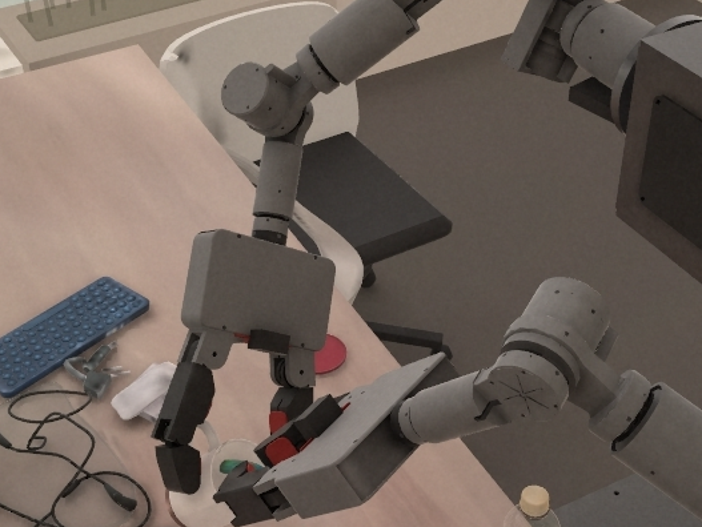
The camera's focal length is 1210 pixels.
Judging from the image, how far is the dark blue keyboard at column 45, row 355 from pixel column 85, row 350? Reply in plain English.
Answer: distance from the dark blue keyboard at column 45, row 355 to pixel column 85, row 350 is roughly 0.06 metres
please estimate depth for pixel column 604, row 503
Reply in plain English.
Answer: Relative to the camera, pixel column 604, row 503 sits at a depth of 2.00 metres.
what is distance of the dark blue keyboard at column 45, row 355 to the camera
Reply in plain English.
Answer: The range from the camera to the dark blue keyboard at column 45, row 355 is 1.77 metres.
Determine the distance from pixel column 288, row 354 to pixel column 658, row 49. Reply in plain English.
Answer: The estimated distance from pixel column 658, row 49 to pixel column 288, row 354 is 0.54 metres.
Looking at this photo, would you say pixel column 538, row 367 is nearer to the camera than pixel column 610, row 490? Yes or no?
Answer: yes
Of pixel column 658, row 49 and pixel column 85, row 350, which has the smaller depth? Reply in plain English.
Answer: Between pixel column 658, row 49 and pixel column 85, row 350, the one that comes first in depth is pixel column 658, row 49.
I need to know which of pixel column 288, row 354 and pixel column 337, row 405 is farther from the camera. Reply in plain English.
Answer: Comparing pixel column 288, row 354 with pixel column 337, row 405, the object at greater depth is pixel column 288, row 354.
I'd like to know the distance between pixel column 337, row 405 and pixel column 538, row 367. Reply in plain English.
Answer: Straight-line distance, pixel column 337, row 405 to pixel column 538, row 367: 0.30 metres.
